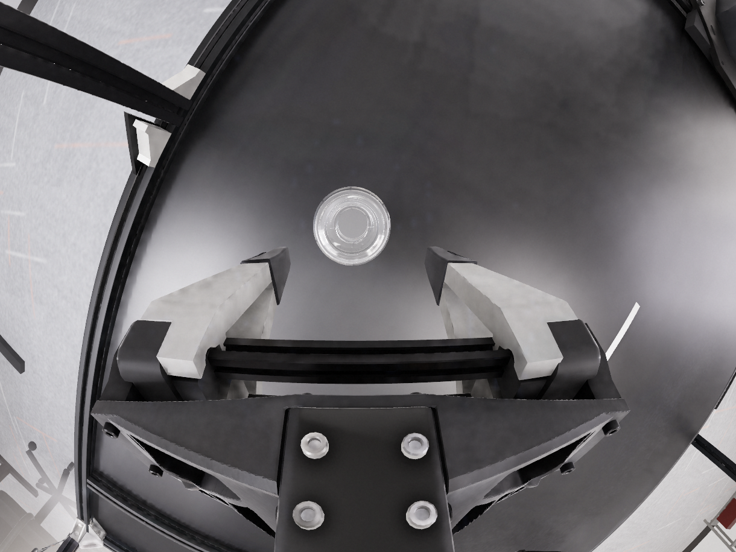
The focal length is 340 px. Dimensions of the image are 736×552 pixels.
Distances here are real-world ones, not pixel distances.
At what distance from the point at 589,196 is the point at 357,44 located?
21.5 centimetres

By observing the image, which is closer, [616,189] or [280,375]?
[280,375]

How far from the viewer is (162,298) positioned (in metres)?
0.09

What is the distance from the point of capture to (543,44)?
0.675ft

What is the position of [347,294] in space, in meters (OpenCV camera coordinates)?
(-0.014, 0.013, 0.243)

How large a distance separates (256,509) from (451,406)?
0.04 meters

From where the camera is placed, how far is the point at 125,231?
205 mm

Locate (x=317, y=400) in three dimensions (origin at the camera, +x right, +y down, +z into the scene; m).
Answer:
(-0.010, 0.024, 0.062)

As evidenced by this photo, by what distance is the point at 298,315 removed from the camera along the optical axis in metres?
0.25

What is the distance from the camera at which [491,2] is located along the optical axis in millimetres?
198

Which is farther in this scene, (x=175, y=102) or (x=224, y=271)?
(x=175, y=102)

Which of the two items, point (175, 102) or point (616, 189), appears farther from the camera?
point (616, 189)

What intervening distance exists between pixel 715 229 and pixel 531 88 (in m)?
0.29

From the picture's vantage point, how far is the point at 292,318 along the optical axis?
246 millimetres

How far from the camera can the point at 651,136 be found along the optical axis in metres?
0.22

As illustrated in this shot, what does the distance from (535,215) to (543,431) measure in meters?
0.21

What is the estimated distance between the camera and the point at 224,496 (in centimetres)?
6.2

